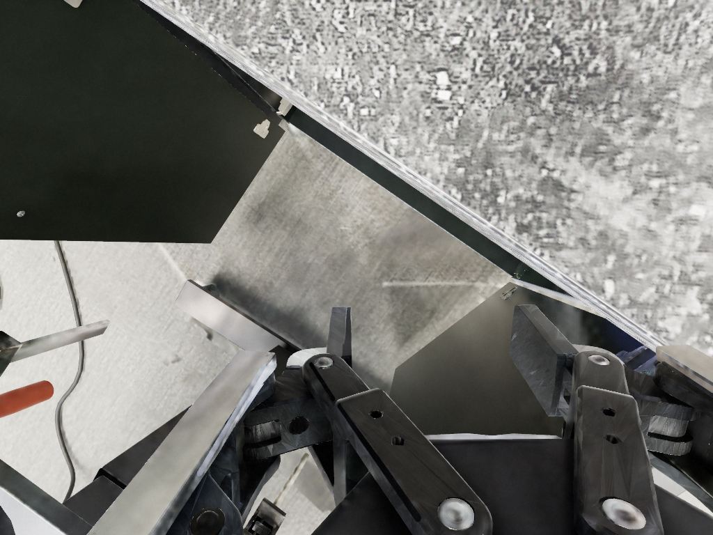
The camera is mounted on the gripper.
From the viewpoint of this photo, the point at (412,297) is 1.07 m away.
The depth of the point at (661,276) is 0.20 m.
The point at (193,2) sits 0.22 m from the camera.
